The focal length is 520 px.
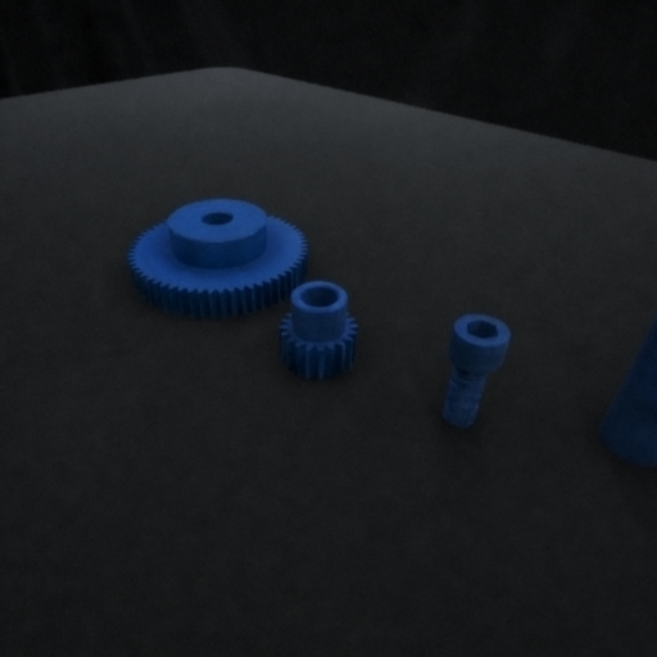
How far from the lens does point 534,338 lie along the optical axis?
0.164 m

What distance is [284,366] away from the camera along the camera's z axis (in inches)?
5.87

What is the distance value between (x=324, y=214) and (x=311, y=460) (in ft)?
0.453

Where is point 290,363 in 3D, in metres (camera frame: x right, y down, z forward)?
(-0.011, 0.010, 0.146)

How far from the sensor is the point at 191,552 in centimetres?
10.3

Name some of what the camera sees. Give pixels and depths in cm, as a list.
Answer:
- small blue gear (316, 311): 13.6 cm
- big blue round gear (176, 277): 16.8 cm
- small blue fastener (483, 331): 12.2 cm

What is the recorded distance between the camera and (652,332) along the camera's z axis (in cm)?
11.1

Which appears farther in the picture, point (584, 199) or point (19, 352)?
point (584, 199)

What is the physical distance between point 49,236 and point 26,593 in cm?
15.3

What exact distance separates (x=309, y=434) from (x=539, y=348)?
0.257 ft

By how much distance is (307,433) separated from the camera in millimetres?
129

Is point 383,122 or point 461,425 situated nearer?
point 461,425

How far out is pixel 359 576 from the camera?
0.328 feet

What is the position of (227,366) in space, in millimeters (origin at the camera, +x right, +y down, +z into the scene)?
(-29, 11, 148)

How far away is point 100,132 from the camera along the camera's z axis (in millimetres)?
322

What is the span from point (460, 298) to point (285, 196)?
4.26 inches

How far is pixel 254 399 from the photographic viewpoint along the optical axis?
0.138m

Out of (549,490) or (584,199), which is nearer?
(549,490)
